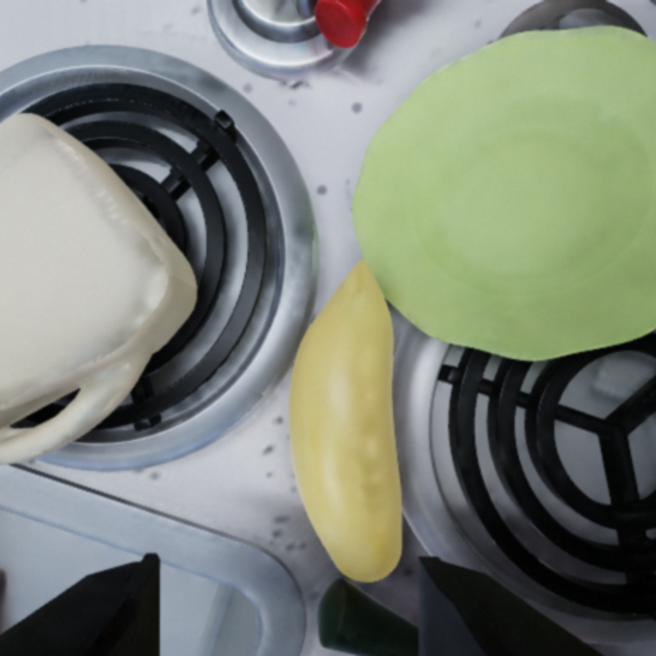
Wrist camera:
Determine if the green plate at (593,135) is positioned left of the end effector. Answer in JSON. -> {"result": false}
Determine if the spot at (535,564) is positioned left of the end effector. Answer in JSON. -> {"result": false}
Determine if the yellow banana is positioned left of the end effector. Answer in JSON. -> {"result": false}
